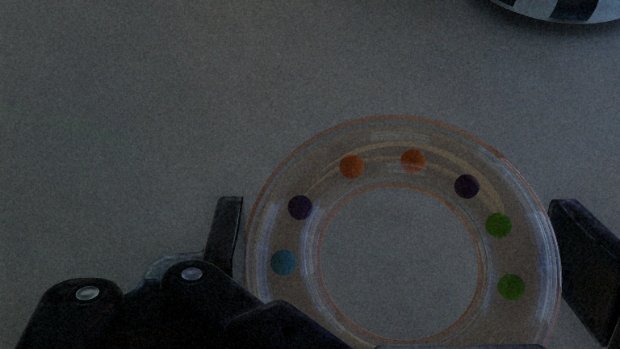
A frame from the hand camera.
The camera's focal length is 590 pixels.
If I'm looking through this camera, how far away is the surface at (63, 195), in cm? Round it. 19 cm from the camera.
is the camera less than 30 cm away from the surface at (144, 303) yes
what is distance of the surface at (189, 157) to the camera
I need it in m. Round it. The surface at (189, 157) sits about 0.20 m away.
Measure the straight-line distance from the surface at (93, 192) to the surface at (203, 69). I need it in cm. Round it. Around 6 cm.
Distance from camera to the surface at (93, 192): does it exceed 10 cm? yes
